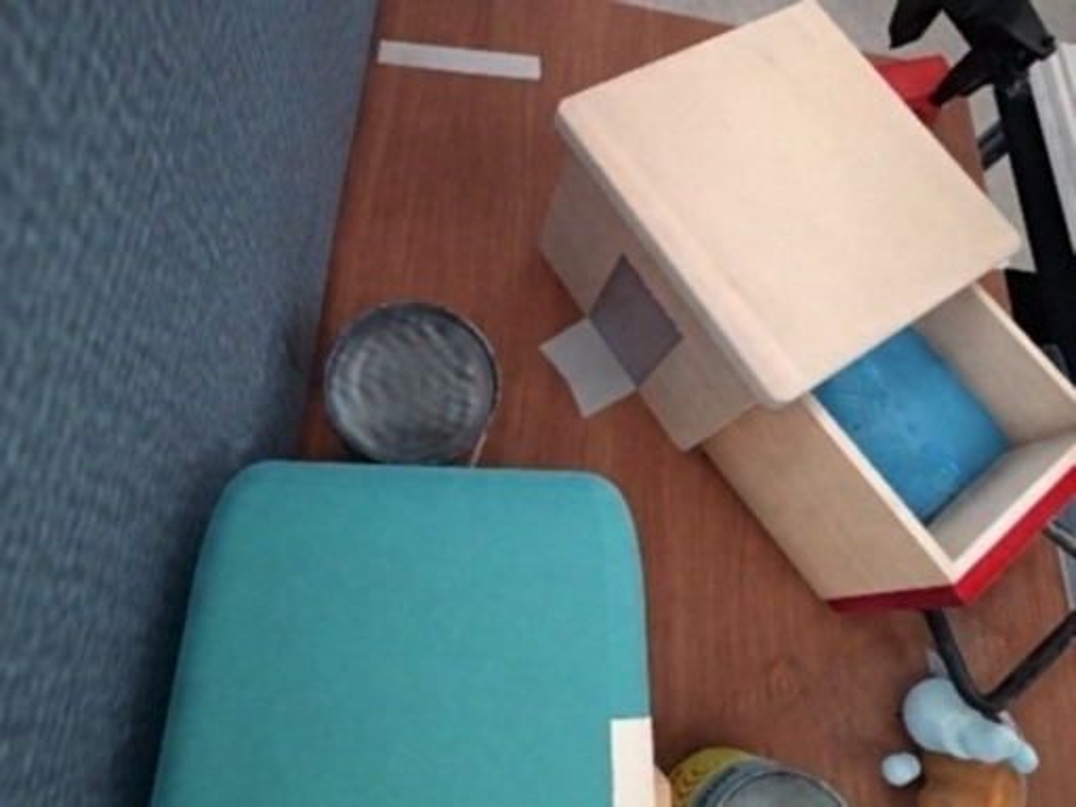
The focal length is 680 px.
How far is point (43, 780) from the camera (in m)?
0.121
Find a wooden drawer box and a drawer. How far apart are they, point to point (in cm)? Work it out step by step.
Wooden drawer box: pixel (734, 223), depth ≈ 26.6 cm
Drawer: pixel (845, 524), depth ≈ 28.1 cm
Difference across the image ≈ 13.0 cm
Depth difference = 28.1 − 26.6 = 1.5 cm
Distance = √(difference across the image² + depth difference²) = √(13.0² + 1.5²) = 13.1 cm
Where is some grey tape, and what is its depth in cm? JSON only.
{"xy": [614, 368], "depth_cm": 34.7}
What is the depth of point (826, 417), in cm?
26.3
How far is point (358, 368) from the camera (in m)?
0.244
